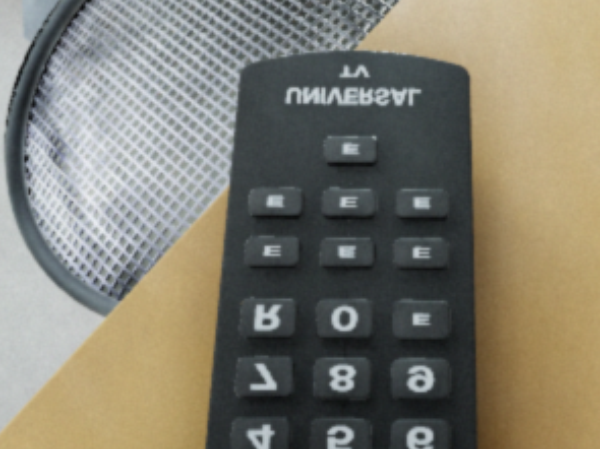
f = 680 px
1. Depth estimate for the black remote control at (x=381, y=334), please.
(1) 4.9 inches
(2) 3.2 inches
1
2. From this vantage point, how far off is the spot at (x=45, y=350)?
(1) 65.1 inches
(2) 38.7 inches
2
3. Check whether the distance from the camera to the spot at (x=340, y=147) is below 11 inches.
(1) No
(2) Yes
2
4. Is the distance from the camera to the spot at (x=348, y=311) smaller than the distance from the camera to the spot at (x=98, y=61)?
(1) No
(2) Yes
2
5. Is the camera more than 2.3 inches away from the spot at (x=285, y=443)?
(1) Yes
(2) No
1
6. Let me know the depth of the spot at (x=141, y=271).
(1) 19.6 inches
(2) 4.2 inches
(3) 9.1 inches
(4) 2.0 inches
1
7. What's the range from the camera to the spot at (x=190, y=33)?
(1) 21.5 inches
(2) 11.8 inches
1
